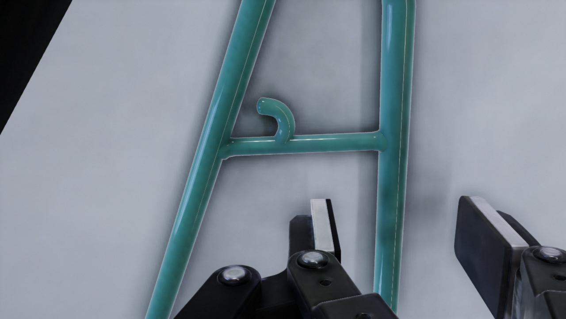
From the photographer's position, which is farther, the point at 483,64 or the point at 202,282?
the point at 202,282

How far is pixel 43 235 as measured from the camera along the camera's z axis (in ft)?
0.573

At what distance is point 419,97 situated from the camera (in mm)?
153

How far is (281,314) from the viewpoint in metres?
0.111

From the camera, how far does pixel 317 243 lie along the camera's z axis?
13.0cm

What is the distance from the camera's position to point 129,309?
19.0 centimetres

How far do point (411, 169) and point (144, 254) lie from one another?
0.323 feet

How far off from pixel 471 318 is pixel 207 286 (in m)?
0.128

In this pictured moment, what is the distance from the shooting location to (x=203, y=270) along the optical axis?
18.2 centimetres

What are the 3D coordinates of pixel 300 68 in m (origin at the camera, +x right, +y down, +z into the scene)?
(0.005, -0.027, 0.148)

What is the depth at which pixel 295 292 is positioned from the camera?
11.0cm

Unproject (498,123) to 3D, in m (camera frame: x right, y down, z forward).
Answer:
(0.068, -0.011, 0.157)

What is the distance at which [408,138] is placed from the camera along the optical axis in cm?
15.0

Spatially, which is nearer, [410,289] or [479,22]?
[479,22]

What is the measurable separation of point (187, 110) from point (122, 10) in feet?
0.112

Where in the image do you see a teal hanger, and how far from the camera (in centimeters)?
(398,89), 14.1 centimeters

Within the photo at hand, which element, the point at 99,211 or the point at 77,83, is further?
the point at 99,211

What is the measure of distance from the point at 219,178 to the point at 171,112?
2.7cm
